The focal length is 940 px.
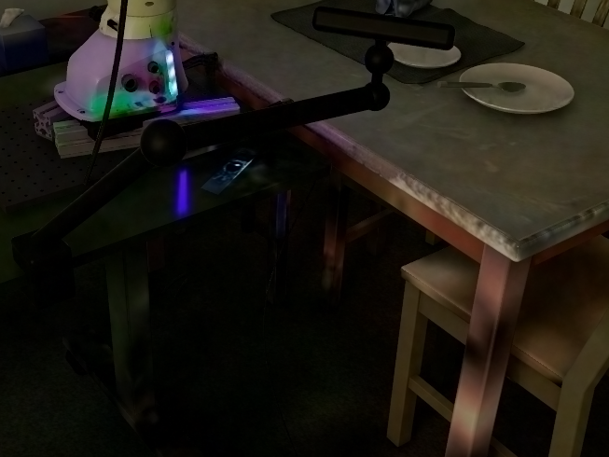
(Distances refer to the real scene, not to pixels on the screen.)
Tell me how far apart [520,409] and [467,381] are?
2.114 ft

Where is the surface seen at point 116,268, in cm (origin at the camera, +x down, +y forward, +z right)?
(7.3, 173.0, -34.8)

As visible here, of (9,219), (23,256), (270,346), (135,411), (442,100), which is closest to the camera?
(23,256)

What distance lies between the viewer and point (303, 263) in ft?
8.368

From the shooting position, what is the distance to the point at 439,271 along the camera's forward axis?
70.04 inches

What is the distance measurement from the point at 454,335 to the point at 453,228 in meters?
0.339

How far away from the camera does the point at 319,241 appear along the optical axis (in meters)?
2.644

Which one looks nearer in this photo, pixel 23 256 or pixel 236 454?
pixel 23 256

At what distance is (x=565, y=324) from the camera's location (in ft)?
5.458

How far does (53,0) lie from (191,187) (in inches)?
68.63

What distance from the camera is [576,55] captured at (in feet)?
6.141

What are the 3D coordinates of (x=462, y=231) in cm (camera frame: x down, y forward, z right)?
(0.5, 145.3, 23.9)

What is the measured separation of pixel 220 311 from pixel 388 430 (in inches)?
22.17

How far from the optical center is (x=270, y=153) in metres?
1.547

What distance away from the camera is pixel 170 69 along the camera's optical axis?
1.509m

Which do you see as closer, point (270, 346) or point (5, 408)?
point (5, 408)

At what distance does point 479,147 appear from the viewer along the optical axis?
153.9 cm
